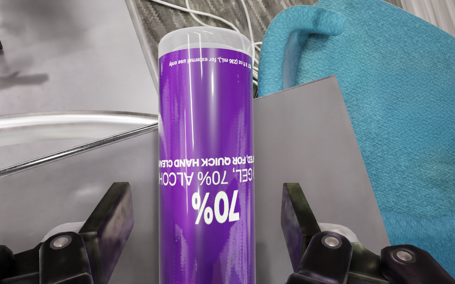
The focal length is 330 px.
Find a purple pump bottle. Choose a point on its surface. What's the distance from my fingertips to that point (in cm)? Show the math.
Where the fingertips would meet: pixel (207, 193), depth: about 15.0 cm
Purple pump bottle: pixel (190, 238), depth: about 14.2 cm
Ahead = object depth - fingertip depth = 14.2 - 15.0 = -0.8 cm
Right of the fingertips: about -0.7 cm
Down from the fingertips: about 1.8 cm
Total distance = sqrt(ahead^2 + right^2 + down^2) = sqrt((-0.8)^2 + (-0.7)^2 + 1.8^2) = 2.1 cm
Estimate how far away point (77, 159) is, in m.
0.17
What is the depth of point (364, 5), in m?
0.75
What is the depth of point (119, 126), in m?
0.25
